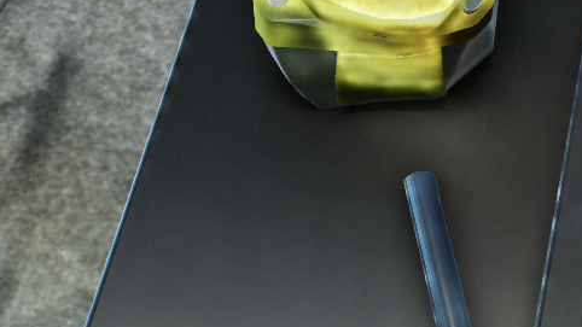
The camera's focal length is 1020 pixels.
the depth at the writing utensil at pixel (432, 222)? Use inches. 12.2 inches.
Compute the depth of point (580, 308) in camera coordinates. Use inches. 11.4 inches.
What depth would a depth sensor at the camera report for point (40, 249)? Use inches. 45.8 inches.
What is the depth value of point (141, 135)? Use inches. 47.6 inches.
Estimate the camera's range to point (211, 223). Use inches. 12.9 inches.
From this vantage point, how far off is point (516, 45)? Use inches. 13.5 inches.
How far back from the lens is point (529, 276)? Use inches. 12.2 inches.
